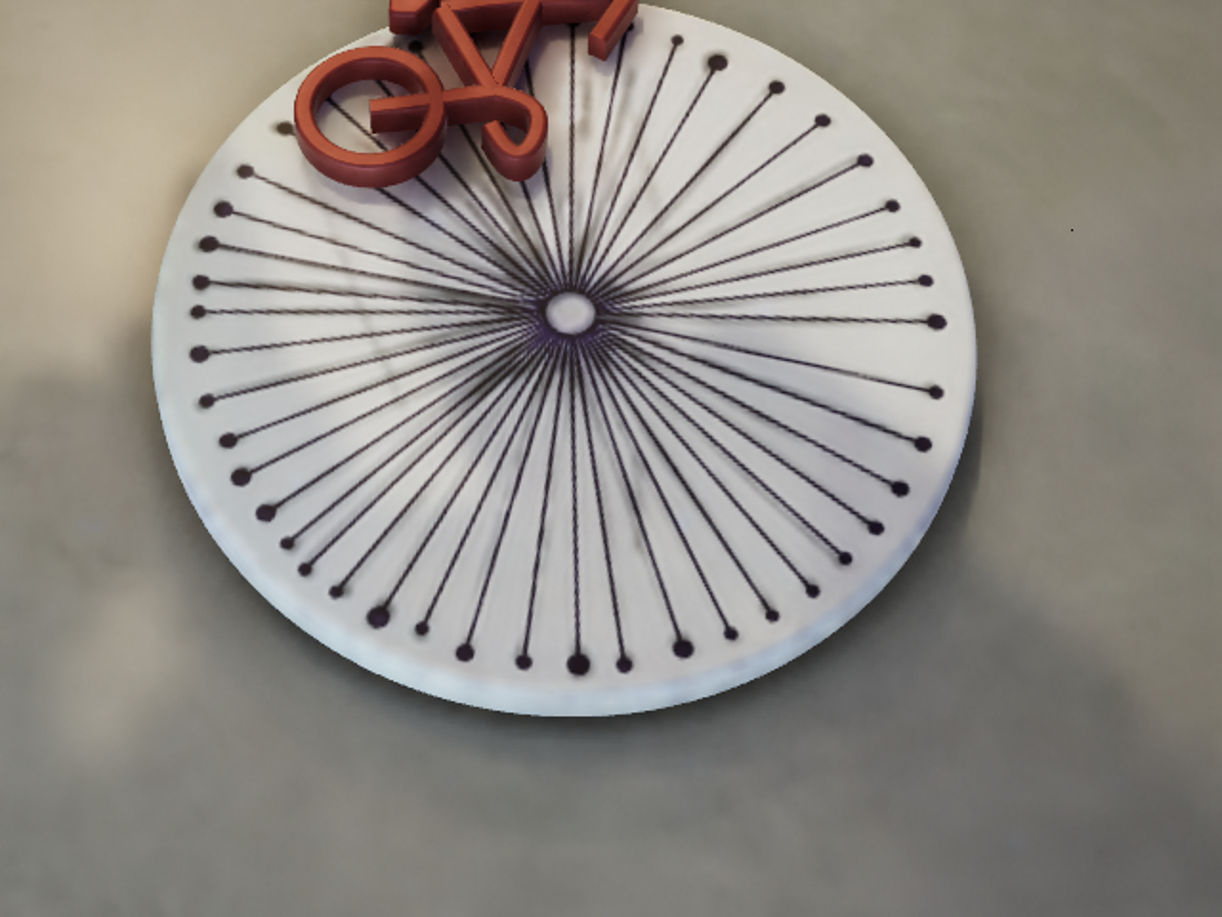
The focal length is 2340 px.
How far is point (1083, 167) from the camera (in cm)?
32.0
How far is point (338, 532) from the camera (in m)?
0.279
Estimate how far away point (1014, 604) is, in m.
0.288
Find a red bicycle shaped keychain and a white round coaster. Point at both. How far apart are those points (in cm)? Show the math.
Red bicycle shaped keychain: pixel (413, 157), depth ≈ 30.0 cm
White round coaster: pixel (447, 488), depth ≈ 28.2 cm
Offset in the image plane ≈ 4.2 cm
Depth offset = 30.0 - 28.2 = 1.8 cm
Straight-line distance = sqrt(offset in the image plane^2 + depth offset^2) = sqrt(4.2^2 + 1.8^2) = 4.6 cm
